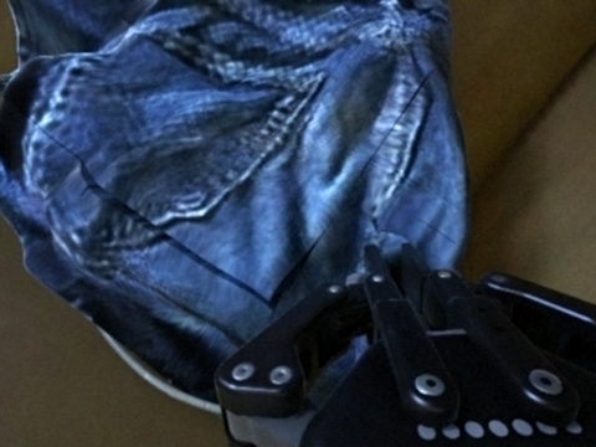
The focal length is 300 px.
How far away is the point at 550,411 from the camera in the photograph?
57mm

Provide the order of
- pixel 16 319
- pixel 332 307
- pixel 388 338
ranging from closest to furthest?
pixel 388 338 → pixel 332 307 → pixel 16 319

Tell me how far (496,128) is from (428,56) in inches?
6.83

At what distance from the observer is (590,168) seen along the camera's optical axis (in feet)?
0.730

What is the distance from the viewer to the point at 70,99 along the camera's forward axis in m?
0.196

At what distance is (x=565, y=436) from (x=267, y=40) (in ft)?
0.889

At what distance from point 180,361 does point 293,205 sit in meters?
0.122

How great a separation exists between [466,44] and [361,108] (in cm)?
16.7

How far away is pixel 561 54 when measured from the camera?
28.0cm

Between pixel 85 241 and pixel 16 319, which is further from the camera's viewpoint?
pixel 16 319

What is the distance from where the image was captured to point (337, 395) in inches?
2.87

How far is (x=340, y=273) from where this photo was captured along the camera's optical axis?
0.178 metres

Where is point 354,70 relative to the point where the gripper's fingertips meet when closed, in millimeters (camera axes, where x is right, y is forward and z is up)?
(-12, 31, 121)

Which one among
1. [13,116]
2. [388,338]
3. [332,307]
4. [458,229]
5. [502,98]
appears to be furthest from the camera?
[502,98]

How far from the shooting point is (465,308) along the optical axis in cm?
8.9

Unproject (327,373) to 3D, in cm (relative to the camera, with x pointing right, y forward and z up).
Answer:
(1.8, 17.5, -8.7)

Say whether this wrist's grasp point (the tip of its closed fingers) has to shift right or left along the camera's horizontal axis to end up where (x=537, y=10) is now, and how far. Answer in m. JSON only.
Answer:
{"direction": "right", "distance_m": 0.171}

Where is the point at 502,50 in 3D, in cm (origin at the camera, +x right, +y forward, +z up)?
(19.5, 27.2, 16.5)

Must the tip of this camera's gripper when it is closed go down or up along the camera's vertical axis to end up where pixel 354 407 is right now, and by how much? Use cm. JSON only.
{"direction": "down", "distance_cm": 2.2}

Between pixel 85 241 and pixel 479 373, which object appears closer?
pixel 479 373

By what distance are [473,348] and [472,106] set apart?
0.288m

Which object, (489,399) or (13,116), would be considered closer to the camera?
(489,399)

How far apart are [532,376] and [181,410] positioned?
9.72 inches

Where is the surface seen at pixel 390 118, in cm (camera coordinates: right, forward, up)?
(5.8, 18.1, 6.5)

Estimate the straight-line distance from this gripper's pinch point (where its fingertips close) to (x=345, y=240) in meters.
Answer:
0.026

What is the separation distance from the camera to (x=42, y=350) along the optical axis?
225mm

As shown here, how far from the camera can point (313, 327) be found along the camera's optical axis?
3.91 inches
